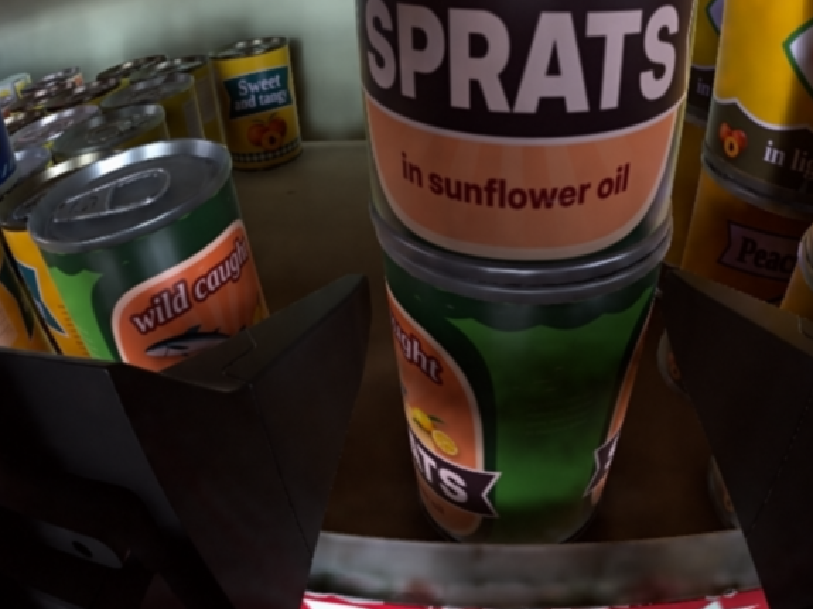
left-right and up-down from the gripper axis to the yellow can at pixel <263, 85> ... 5.4 in to the left, 1.1 in up
camera range to the yellow can at pixel <263, 85> ... 11.6 in
the surface at <675, 229> left-right offset from the fingertips ... 2.6 in to the right
the surface at <675, 229> ahead of fingertips along the approach axis ... 3.2 in
